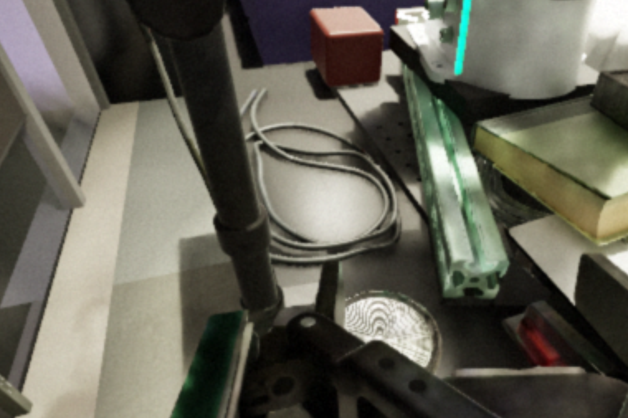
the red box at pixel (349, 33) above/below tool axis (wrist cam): 10 centimeters up
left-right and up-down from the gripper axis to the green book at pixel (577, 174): 11 centimeters right, then 1 centimeter up
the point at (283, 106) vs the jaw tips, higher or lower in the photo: higher
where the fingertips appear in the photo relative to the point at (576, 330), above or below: above
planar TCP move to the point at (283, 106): 13 centimeters left, then 2 centimeters up
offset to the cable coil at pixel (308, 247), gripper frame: 8 centimeters left, then 6 centimeters down, then 15 centimeters forward
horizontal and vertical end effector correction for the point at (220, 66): 9 centimeters left, then 7 centimeters up
